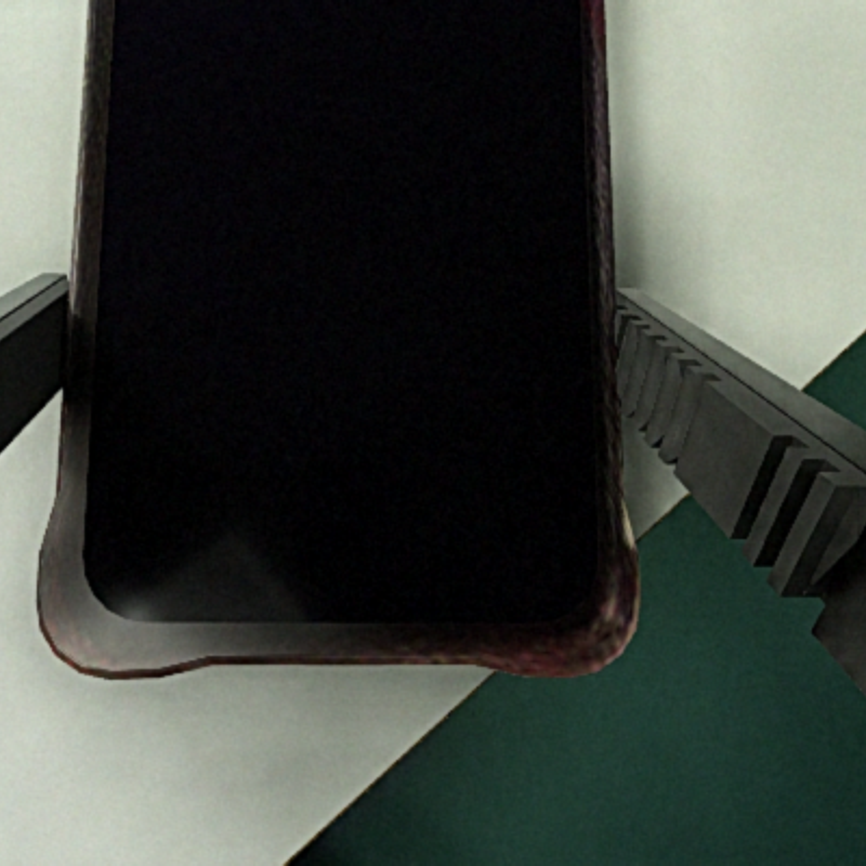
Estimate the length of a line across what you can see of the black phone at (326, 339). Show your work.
True size ≈ 7.7 cm
Edge pixels: (64, 339), (614, 339)
Size in the image = 614 - 64 = 550 px
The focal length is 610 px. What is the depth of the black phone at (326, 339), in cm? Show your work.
Depth = focal length · true size / size in the image = 610 · 7.7 / 550 = 8.5 cm
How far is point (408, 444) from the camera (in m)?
0.084
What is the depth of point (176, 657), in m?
0.080
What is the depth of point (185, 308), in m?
0.084
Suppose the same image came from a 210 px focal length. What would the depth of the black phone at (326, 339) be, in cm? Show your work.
Depth = focal length · true size / size in the image = 210 · 7.7 / 550 = 2.9 cm
